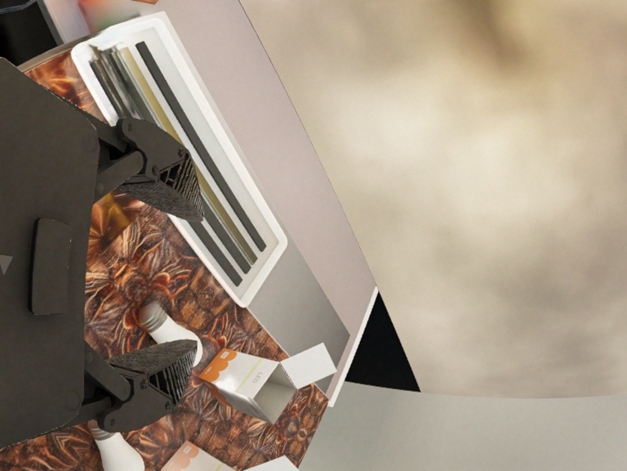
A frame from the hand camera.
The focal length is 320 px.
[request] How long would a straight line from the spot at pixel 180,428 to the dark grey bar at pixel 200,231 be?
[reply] around 8.8 inches
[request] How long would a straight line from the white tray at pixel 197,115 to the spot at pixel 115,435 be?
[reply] around 13.5 inches
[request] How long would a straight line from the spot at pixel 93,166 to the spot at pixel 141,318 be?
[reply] around 9.0 inches
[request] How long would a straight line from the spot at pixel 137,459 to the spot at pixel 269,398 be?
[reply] around 6.2 inches
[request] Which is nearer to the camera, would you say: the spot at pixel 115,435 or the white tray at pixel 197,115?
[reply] the spot at pixel 115,435
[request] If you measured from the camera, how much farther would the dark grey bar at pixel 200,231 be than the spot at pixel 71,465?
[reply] around 6.1 inches
